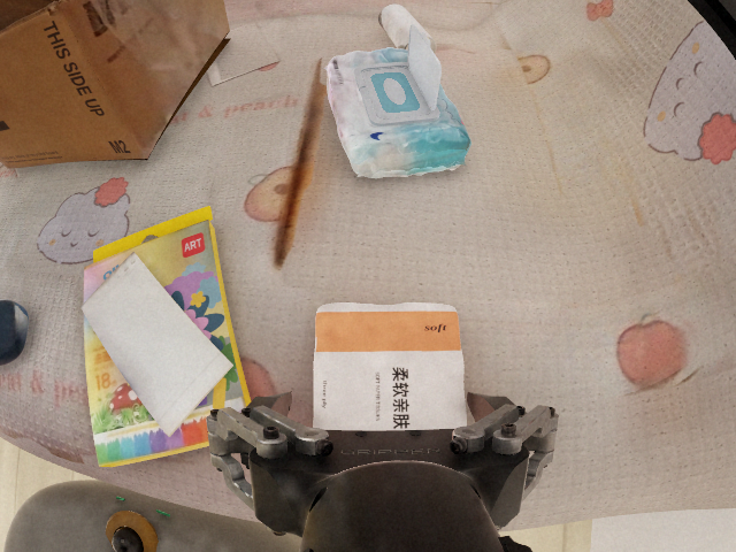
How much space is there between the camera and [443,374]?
0.694ft

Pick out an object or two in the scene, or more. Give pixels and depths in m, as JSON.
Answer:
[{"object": "baby wipes pack", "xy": [407, 127], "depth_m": 0.304}, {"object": "crayon box", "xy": [202, 288], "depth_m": 0.262}, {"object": "white rectangular slab", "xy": [140, 324], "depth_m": 0.243}]

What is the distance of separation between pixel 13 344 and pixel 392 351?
32.9cm

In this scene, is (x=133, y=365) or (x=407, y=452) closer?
(x=407, y=452)

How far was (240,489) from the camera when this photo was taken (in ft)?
0.412

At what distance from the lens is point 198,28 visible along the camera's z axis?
0.352 metres

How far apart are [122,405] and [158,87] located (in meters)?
0.303

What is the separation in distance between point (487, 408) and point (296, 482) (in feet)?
0.360

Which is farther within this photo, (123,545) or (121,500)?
(121,500)

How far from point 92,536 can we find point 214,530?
15.9cm

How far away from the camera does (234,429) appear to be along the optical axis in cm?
12.6

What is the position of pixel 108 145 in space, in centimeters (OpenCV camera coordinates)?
(-26.5, -13.3, 31.2)

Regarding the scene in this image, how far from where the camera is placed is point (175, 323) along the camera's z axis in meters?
0.245

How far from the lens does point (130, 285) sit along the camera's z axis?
25.6cm

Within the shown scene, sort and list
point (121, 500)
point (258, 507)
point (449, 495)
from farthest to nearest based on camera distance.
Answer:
1. point (121, 500)
2. point (258, 507)
3. point (449, 495)

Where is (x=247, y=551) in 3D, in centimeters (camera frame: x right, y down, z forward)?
(-13.1, 30.0, 32.6)

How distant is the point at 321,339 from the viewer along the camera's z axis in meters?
0.221

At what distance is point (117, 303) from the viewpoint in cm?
24.9
